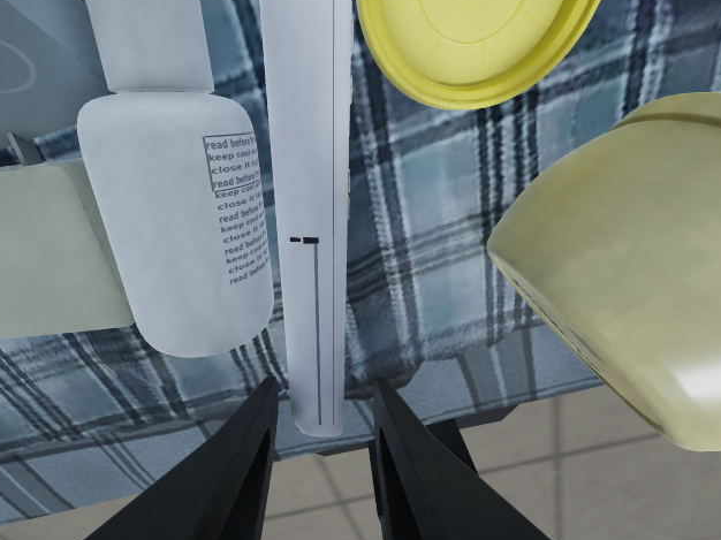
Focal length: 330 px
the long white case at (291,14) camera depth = 5.5cm.
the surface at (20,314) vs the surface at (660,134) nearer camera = The surface at (660,134).
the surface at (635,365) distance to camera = 6.4cm.
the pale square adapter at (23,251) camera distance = 8.4cm.
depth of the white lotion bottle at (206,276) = 7.6cm.
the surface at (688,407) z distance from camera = 6.3cm.
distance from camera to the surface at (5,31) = 5.6cm.
